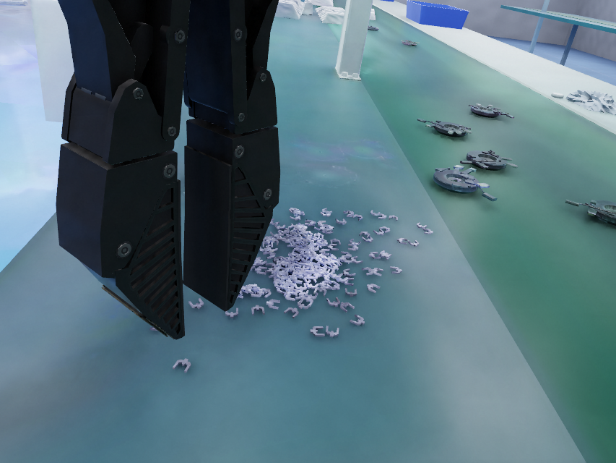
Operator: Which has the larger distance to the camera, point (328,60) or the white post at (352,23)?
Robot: Point (328,60)
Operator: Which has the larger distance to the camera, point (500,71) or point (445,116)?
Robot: Point (500,71)
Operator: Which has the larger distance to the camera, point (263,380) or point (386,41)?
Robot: Point (386,41)
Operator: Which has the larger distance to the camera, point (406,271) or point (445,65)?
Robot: Point (445,65)
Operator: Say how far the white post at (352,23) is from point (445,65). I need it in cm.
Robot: About 38.7 cm
